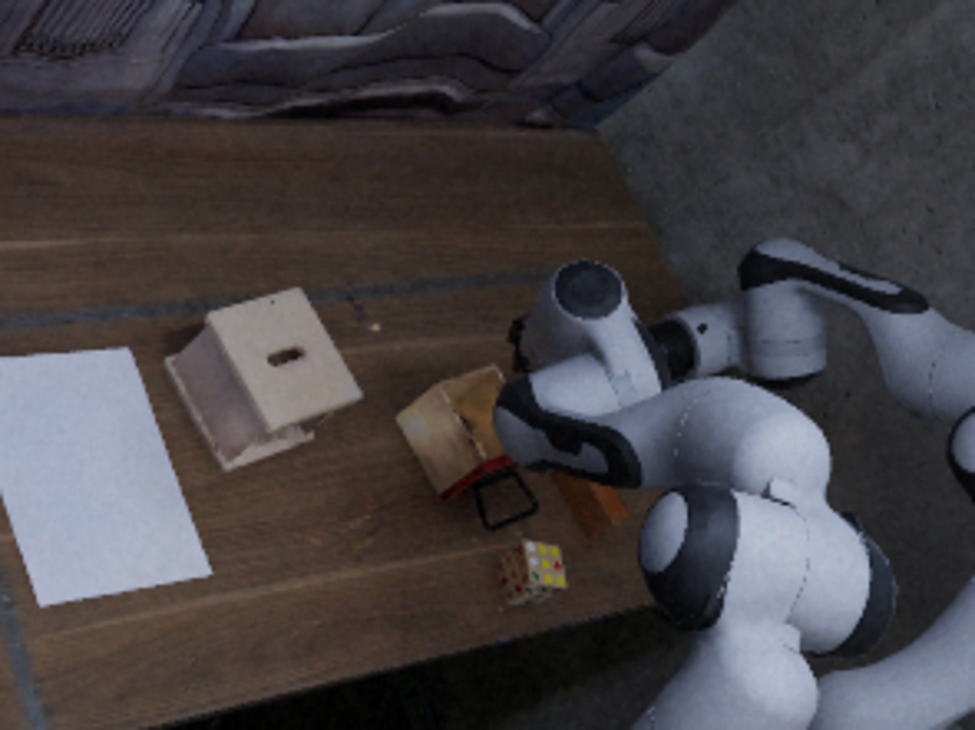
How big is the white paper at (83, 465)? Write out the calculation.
True size ≈ 27.8 cm
Opposite edges: (46, 353), (125, 590)
Size in the image = sqrt((125 - 46)^2 + (590 - 353)^2) = 250 px
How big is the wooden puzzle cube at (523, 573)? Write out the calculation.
True size ≈ 7.9 cm
Opposite edges: (499, 583), (561, 560)
Size in the image = sqrt((561 - 499)^2 + (583 - 560)^2) = 66 px
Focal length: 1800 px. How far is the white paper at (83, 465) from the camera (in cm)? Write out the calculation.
Depth = focal length * true size / size in the image = 1800 * 27.8 / 250 = 200.2 cm
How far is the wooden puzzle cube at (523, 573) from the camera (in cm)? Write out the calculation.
Depth = focal length * true size / size in the image = 1800 * 7.9 / 66 = 215.5 cm
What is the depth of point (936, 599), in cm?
240.2
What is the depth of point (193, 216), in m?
2.210
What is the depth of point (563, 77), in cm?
261.4
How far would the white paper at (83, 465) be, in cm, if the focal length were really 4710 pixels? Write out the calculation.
Depth = focal length * true size / size in the image = 4710 * 27.8 / 250 = 523.8 cm
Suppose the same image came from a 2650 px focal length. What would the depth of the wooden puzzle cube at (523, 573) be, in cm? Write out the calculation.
Depth = focal length * true size / size in the image = 2650 * 7.9 / 66 = 317.2 cm
